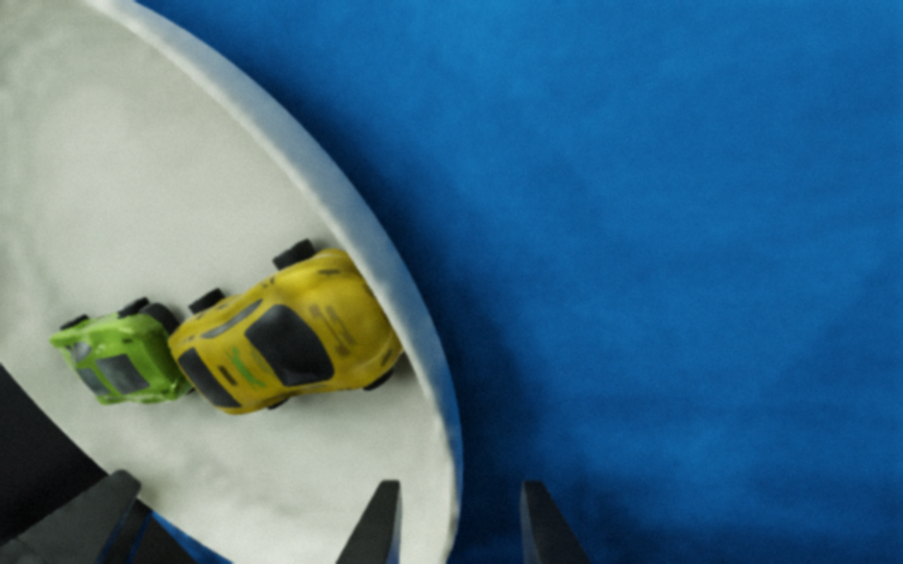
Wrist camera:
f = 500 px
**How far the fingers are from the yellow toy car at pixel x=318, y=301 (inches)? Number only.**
2.1

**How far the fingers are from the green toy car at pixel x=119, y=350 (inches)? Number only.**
4.5

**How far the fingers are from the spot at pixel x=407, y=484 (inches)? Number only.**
1.8

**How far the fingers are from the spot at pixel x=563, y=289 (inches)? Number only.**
2.0

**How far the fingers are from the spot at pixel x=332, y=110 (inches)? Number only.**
3.4

